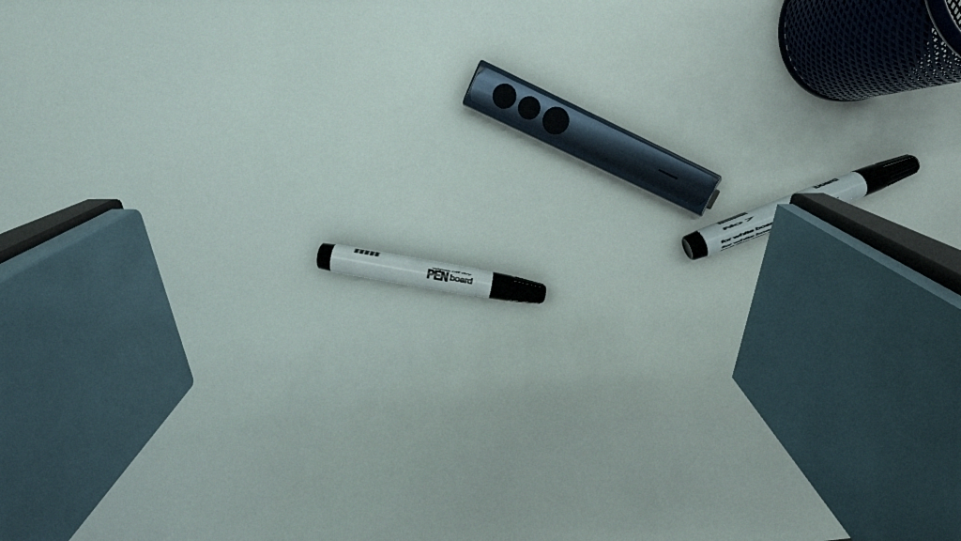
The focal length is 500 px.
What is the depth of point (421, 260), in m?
0.289
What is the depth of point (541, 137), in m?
0.275
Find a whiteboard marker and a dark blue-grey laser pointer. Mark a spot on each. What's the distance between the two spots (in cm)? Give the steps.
Whiteboard marker: pixel (419, 277), depth: about 28.5 cm
Dark blue-grey laser pointer: pixel (571, 131), depth: about 27.3 cm
Offset in the image plane: about 11.7 cm
Depth offset = 28.5 - 27.3 = 1.2 cm
Distance = sqrt(offset in the image plane^2 + depth offset^2) = sqrt(11.7^2 + 1.2^2) = 11.8 cm
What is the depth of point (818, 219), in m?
0.060
